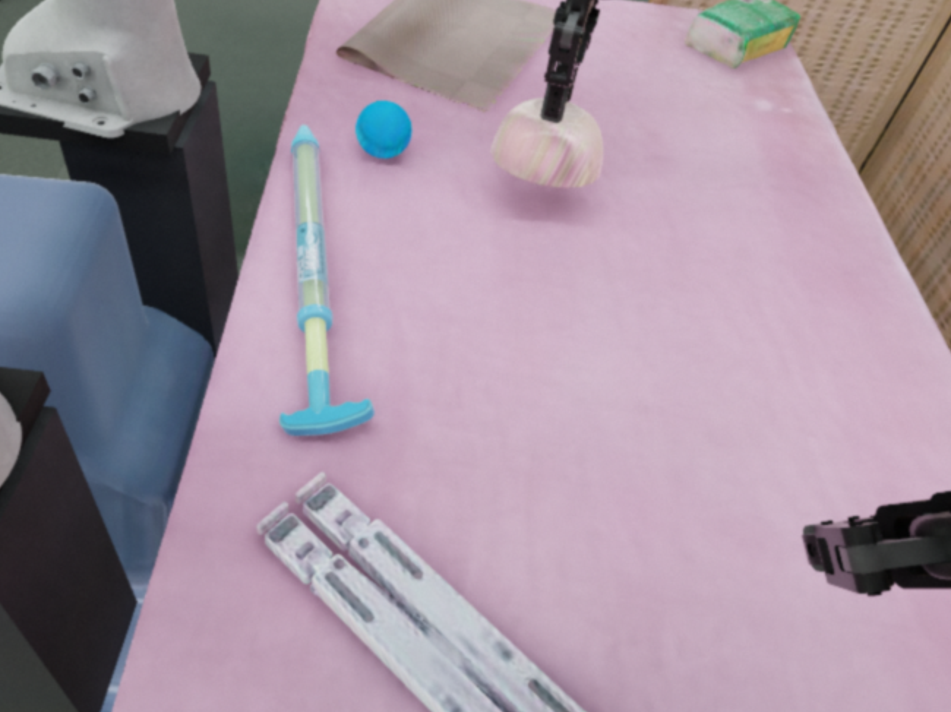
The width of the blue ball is 6.3 cm.
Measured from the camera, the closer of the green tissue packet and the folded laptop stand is the folded laptop stand.
